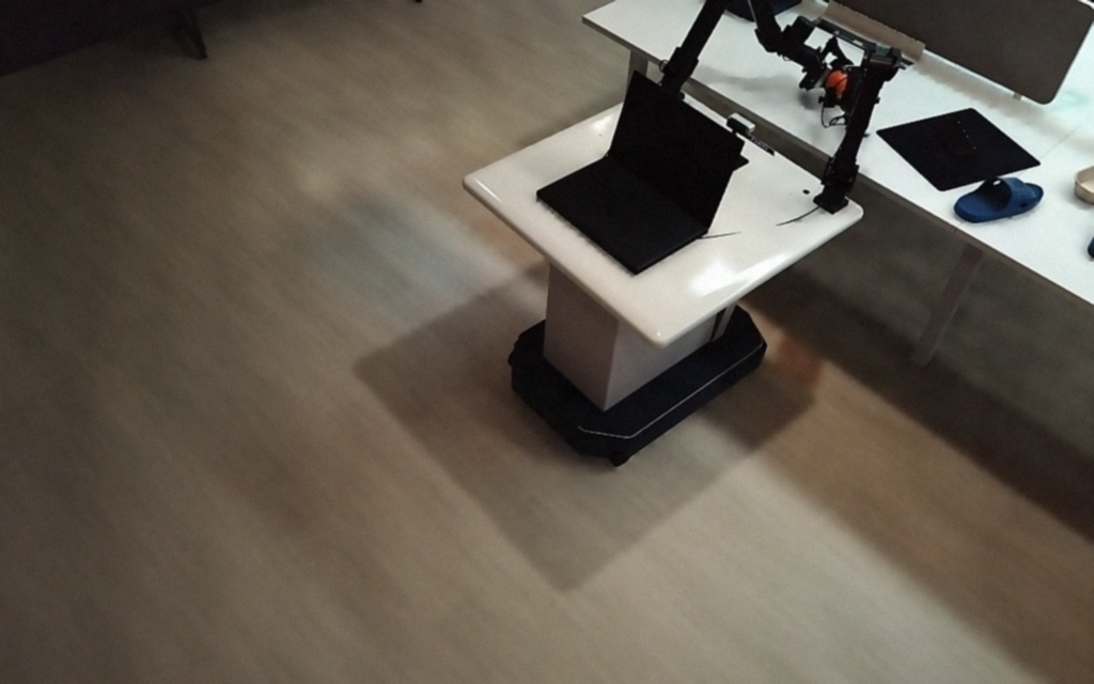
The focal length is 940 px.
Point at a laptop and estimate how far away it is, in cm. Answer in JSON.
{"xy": [661, 134], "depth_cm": 240.7}
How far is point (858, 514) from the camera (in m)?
2.734
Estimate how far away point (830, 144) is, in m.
2.692
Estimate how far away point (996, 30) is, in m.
2.836
